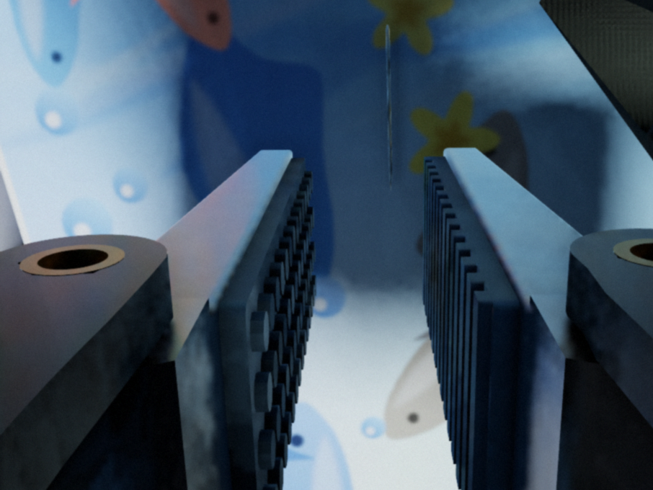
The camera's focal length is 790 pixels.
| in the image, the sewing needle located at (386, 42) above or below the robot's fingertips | above |
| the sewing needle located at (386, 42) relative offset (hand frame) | right 0.004 metres, up 0.024 metres, forward 0.064 metres |
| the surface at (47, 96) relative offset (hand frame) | left 0.071 metres, up 0.012 metres, forward 0.067 metres |
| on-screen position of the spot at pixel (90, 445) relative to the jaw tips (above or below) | below |
